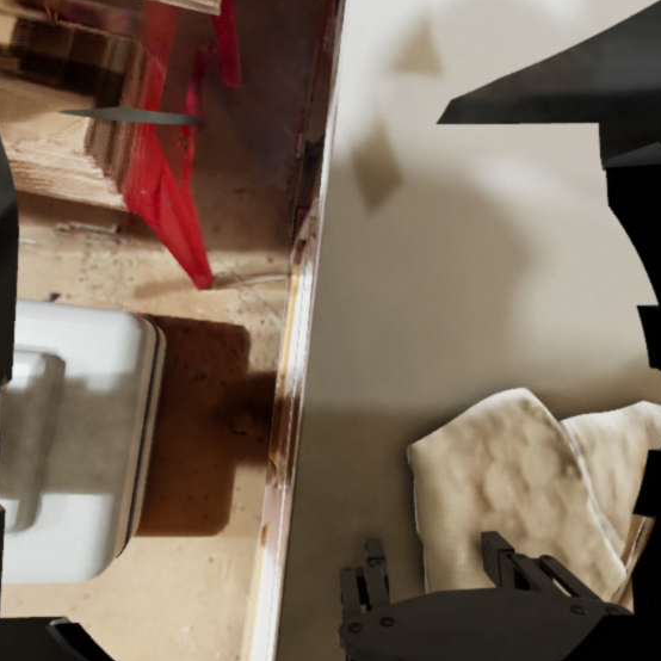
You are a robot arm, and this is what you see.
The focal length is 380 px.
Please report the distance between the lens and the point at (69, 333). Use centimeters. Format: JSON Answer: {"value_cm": 70.4}
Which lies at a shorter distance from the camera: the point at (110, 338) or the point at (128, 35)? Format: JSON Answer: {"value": "point at (128, 35)"}
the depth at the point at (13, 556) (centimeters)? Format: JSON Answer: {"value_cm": 64.0}
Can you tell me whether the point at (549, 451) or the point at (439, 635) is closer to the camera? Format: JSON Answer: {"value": "point at (439, 635)"}
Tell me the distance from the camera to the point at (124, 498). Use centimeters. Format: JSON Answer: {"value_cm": 72.8}
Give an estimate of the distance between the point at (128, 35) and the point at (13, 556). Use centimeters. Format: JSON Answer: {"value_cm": 78.8}
